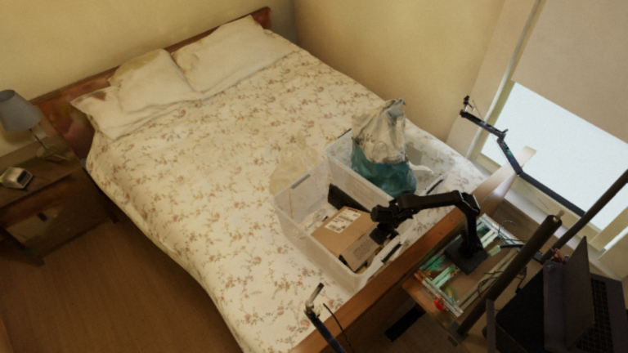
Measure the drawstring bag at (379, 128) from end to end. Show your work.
Physical size: about 27.2 cm
Edges: (379, 107), (379, 162)
Apparent size = 162 - 107 = 55 px
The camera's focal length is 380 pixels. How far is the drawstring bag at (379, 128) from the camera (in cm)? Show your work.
Depth = focal length * physical size / apparent size = 380 * 27.2 / 55 = 187.9 cm
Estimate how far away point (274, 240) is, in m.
1.85
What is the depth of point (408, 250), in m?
1.71
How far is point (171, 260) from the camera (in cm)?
264.3
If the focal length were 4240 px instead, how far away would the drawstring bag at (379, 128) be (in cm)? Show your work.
Depth = focal length * physical size / apparent size = 4240 * 27.2 / 55 = 2096.9 cm
